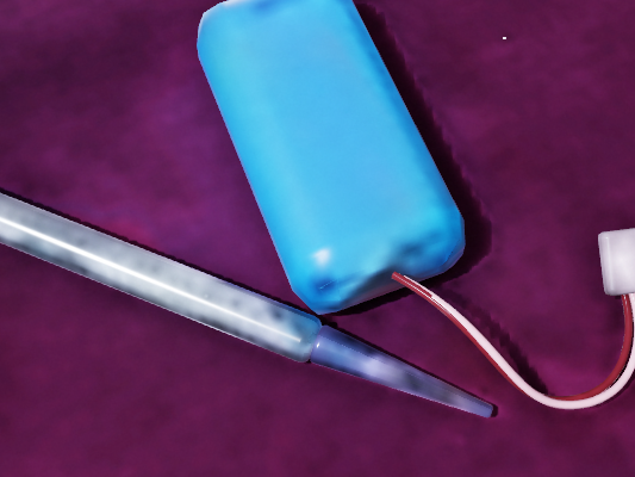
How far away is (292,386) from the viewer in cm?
19.9

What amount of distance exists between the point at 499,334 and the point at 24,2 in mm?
135

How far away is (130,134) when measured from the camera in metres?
0.226

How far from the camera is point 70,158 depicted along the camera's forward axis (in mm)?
223

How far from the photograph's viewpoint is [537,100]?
0.231 m

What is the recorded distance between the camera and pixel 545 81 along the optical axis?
233 mm

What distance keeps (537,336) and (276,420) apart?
5.4 centimetres

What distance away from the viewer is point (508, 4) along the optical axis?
24.4cm

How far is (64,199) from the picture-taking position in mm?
218

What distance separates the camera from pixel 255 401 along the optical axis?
19.7cm

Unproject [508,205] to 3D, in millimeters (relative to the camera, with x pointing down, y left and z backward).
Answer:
(-7, -40, -218)

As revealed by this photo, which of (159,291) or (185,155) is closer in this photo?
(159,291)

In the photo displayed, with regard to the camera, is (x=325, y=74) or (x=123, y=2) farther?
(x=123, y=2)

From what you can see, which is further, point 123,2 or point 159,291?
point 123,2

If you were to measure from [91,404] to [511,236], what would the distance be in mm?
91

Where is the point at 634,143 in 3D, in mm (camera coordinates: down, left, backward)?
(-21, -69, -225)

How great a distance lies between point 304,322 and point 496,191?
0.054 metres
